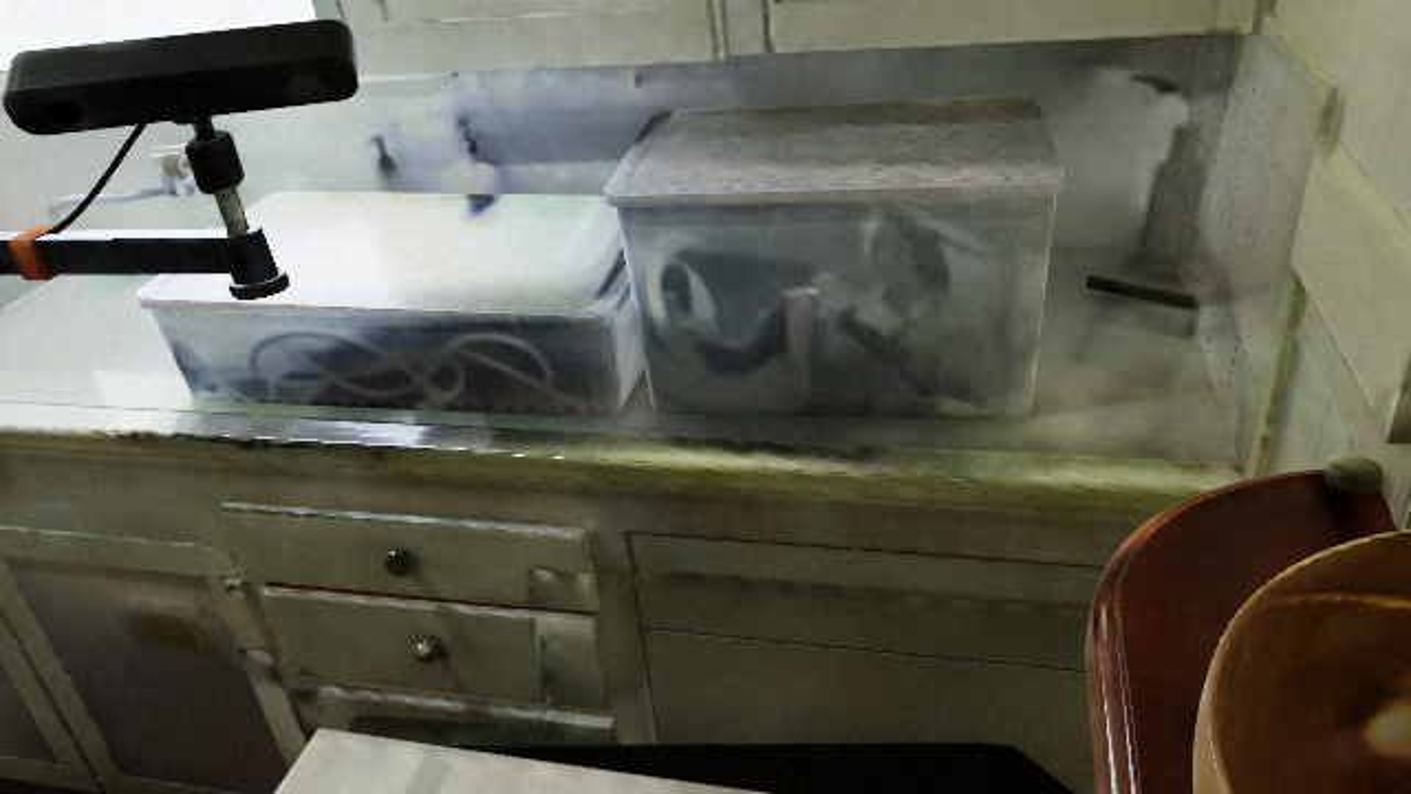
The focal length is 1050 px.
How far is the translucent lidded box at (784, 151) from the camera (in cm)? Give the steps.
True span ≈ 42.4 cm
Edge pixels: (626, 156), (1053, 145)
Span in the image = √((1053 - 626)² + (156 - 145)²) = 427 px
Distance = focal length × true span / span in the image = 1050 × 42.4 / 427 = 104.3 cm
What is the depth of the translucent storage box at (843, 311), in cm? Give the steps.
True span ≈ 39.6 cm
Edge pixels: (637, 318), (1042, 306)
Span in the image = √((1042 - 637)² + (318 - 306)²) = 405 px
Distance = focal length × true span / span in the image = 1050 × 39.6 / 405 = 102.7 cm
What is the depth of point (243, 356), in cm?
120.8
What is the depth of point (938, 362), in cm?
104.3
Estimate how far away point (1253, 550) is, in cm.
61.6
